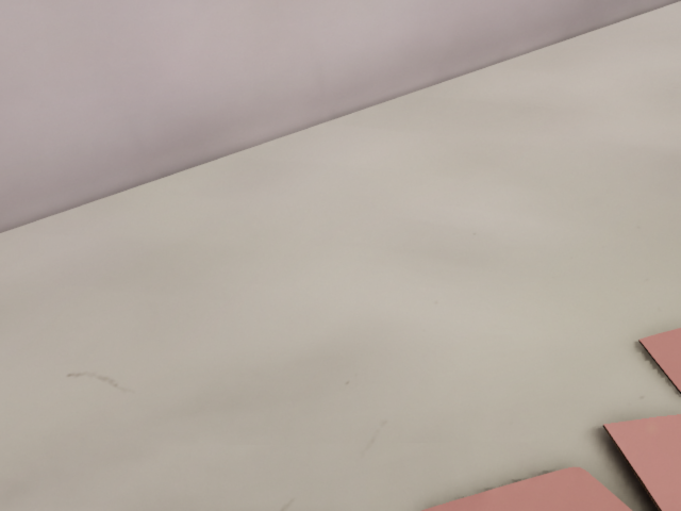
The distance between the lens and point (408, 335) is 27 centimetres.
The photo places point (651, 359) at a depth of 23 centimetres.
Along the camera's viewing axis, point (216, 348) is 28 centimetres out.
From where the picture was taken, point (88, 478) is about 23 centimetres away.
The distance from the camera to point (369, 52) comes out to 52 centimetres.
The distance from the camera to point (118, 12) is 42 centimetres.
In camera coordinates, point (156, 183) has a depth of 45 centimetres.
